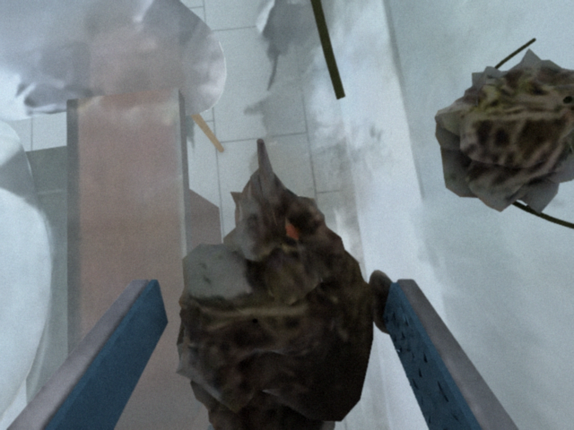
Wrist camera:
Euclidean distance to the point at (508,114) from fingertips (mm): 108
the point at (465,164) lateral side vs the fingertips: right
the point at (465,164) height off gripper centerline, wrist view (mm; count up as positive): +40
